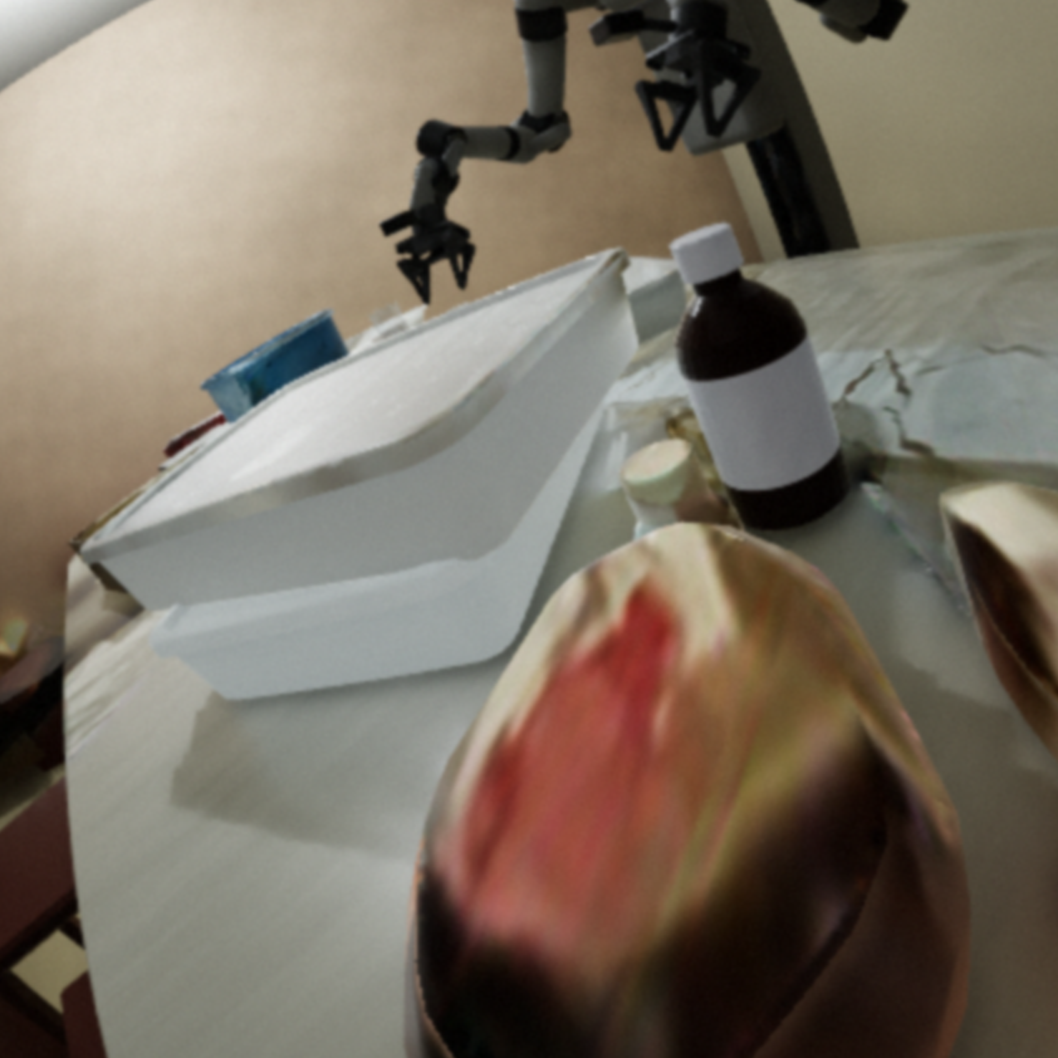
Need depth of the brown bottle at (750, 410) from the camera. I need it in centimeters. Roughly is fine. It's roughly 31 cm from the lens.
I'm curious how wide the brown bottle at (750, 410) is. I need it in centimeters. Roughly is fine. It's about 6 cm across.
